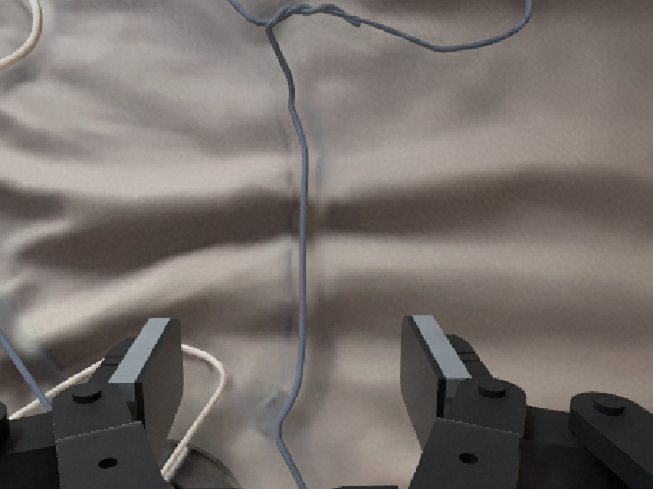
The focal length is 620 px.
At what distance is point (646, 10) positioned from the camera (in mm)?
240

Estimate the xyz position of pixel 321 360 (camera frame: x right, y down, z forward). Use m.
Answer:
(-0.002, 0.042, 0.225)

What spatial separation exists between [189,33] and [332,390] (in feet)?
0.471

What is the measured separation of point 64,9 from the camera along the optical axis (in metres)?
0.232

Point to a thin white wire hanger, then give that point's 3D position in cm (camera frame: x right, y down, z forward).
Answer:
(213,400), at (-3.8, 5.2, 20.6)

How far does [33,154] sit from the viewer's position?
0.734 feet

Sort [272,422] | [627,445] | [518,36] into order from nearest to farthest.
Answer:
[627,445], [272,422], [518,36]

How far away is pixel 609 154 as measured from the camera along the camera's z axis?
0.234 metres

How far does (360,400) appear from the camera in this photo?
0.223m

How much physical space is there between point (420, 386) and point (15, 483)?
80mm

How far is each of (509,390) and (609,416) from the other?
1.6 centimetres

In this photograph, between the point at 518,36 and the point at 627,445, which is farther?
the point at 518,36

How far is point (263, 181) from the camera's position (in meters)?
0.229

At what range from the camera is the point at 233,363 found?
22.2 centimetres

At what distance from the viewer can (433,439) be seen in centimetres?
8.8

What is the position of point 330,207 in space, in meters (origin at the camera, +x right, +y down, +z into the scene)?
(0.001, -0.014, 0.230)

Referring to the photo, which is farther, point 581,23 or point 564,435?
point 581,23

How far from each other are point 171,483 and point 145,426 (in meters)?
0.104
